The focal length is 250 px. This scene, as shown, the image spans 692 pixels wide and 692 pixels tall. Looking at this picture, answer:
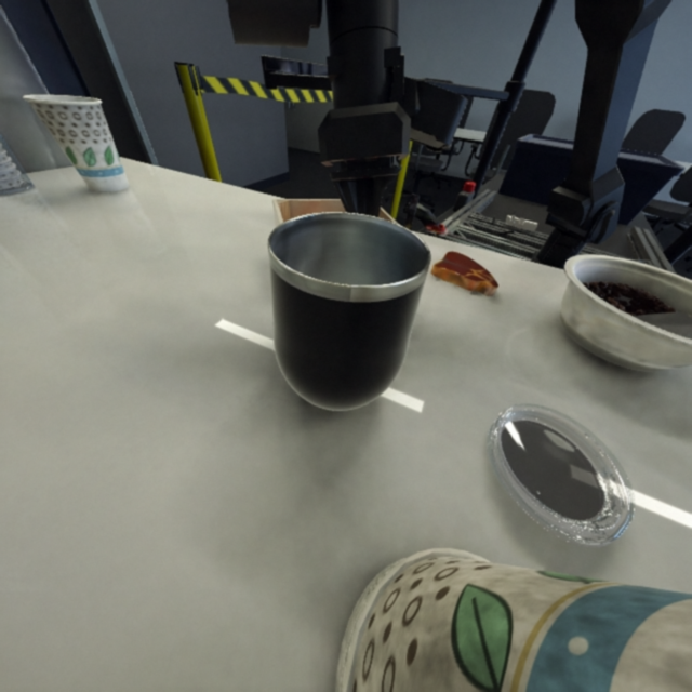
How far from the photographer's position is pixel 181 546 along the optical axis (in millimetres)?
128

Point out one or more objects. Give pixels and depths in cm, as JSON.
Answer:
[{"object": "white bowl", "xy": [609, 322], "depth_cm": 22.3}, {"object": "black tumbler", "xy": [345, 289], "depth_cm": 9.7}, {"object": "paper cup", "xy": [56, 112], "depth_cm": 35.8}]

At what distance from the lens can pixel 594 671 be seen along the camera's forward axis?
0.101 ft

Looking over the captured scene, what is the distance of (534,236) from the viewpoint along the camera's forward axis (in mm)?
640

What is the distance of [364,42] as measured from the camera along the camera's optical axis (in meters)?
0.187

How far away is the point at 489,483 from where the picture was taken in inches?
6.35

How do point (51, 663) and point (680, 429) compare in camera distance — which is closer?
point (51, 663)

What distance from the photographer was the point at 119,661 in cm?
10.2

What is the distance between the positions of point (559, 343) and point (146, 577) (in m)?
0.367

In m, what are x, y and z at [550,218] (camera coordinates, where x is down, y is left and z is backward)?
(-0.231, -0.372, -0.456)

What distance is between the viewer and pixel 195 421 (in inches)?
6.82

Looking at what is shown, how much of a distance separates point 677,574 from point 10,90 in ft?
3.219

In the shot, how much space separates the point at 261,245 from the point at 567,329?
0.387m

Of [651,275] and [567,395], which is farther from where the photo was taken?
[651,275]

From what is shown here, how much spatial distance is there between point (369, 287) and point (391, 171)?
6.28 inches

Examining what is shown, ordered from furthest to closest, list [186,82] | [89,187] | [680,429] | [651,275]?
1. [186,82]
2. [89,187]
3. [651,275]
4. [680,429]

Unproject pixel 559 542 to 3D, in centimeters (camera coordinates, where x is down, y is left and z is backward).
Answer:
(11.2, -12.1, -14.3)

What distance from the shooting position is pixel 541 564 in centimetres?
13.5
